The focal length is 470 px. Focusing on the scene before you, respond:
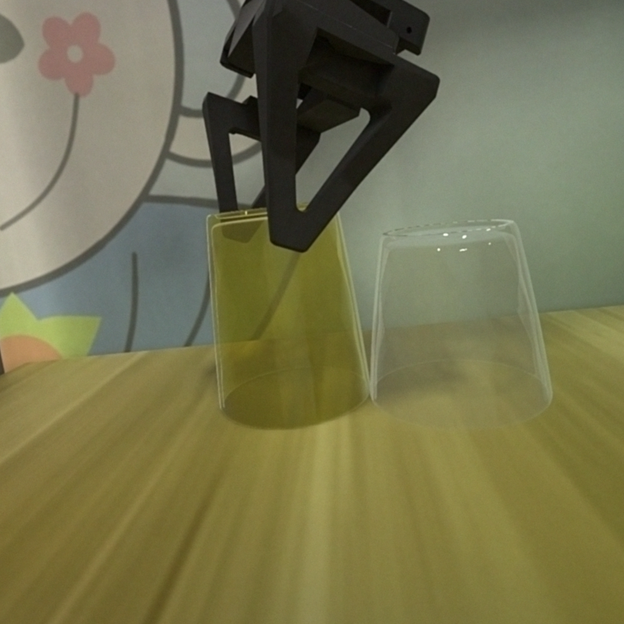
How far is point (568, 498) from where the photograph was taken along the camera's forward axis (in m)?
0.139

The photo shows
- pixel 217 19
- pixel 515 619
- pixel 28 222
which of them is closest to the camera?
pixel 515 619

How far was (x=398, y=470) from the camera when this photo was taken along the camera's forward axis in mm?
162

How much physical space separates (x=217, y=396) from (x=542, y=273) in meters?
0.246

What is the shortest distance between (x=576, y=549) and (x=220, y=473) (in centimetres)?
11.1

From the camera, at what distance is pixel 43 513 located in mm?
160

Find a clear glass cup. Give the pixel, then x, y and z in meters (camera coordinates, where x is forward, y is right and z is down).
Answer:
(448,375), at (0.181, 0.052, 0.024)

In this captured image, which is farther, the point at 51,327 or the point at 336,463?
the point at 51,327

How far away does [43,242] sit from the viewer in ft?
1.142

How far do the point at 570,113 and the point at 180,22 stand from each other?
0.895 ft

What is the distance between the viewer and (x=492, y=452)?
0.547 feet

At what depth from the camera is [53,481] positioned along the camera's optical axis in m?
0.180

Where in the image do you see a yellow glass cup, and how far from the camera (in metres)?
[298, 378], 0.196 metres

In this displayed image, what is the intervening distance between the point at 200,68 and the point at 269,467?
0.896ft

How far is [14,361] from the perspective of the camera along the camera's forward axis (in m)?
0.372

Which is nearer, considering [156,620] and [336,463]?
[156,620]

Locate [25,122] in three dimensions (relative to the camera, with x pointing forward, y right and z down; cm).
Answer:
(32.8, -20.7, -13.7)

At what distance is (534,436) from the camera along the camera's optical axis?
0.569ft

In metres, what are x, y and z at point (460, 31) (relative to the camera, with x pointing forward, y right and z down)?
(0.303, 0.099, -0.186)
